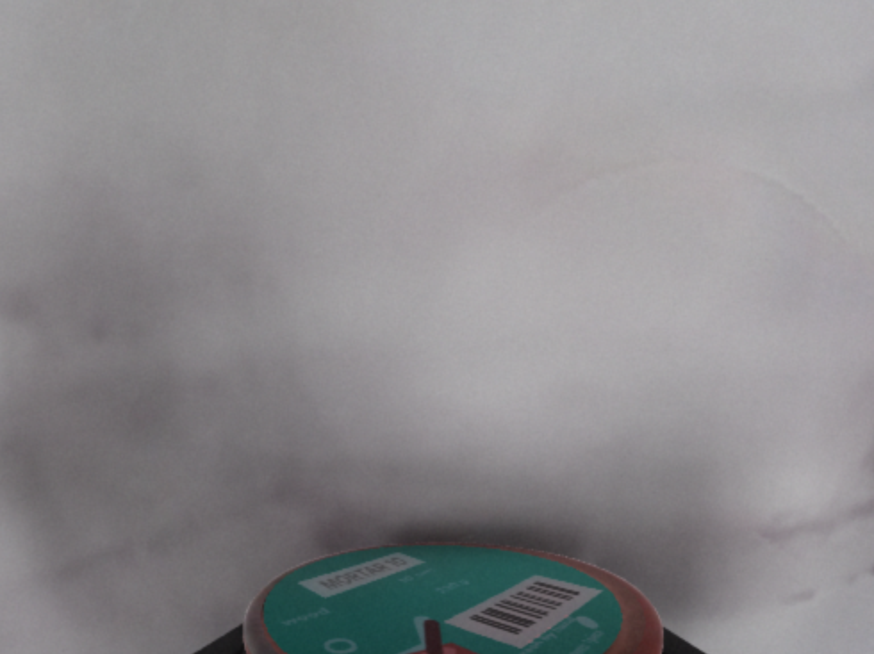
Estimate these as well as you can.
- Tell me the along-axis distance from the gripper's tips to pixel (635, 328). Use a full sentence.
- To be level with pixel (635, 328), the gripper must still advance 3 centimetres.
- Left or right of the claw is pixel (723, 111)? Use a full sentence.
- For alignment with pixel (723, 111), the direction of travel is right.
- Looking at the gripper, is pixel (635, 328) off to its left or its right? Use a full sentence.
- For alignment with pixel (635, 328), the direction of travel is right.
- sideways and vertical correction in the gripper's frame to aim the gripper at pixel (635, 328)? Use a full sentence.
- To center pixel (635, 328) on the tool axis, the gripper moves 4 centimetres to the right and 6 centimetres up.
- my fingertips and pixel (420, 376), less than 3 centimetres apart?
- no
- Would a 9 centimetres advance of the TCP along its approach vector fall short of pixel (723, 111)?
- no
